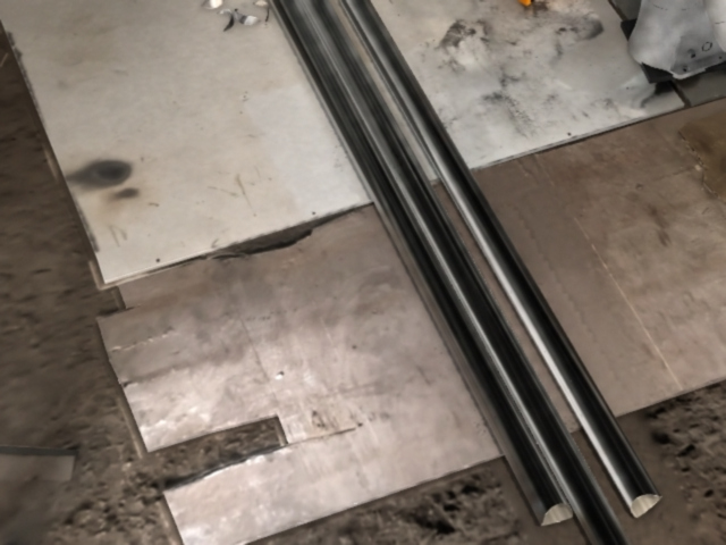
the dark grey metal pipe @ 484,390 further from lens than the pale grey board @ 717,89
No.
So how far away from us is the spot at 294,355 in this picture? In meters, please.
2.84
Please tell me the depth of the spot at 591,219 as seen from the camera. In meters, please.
3.02
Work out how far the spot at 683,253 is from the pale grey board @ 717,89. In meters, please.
0.43
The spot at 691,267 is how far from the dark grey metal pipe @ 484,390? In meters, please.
0.48
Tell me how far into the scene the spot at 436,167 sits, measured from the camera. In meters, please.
3.07
